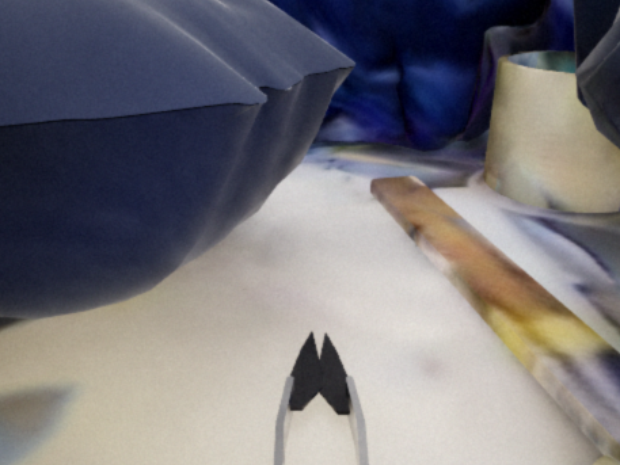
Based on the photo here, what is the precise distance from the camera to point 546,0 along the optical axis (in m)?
0.33

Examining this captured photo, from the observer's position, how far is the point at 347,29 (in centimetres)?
39.2

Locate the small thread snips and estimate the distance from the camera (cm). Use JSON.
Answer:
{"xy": [328, 368], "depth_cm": 18.4}

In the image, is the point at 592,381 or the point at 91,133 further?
the point at 592,381

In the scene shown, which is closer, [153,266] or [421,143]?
[153,266]

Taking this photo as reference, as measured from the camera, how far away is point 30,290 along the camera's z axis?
0.15 meters

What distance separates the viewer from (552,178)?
0.31 m

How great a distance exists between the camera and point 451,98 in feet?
1.25

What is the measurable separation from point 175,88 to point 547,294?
0.507 ft

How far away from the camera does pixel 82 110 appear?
0.12 metres

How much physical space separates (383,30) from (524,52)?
0.09 m

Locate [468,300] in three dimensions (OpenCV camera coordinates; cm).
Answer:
(6.0, 2.6, 22.7)

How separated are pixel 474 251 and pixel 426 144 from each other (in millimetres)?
153

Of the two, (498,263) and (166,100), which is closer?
(166,100)

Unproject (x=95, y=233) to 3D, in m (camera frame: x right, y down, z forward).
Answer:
(-0.050, 0.000, 0.142)

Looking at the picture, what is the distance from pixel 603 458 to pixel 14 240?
145mm

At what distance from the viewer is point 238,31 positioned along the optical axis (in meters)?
0.17

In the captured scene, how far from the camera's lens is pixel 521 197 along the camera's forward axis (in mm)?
321
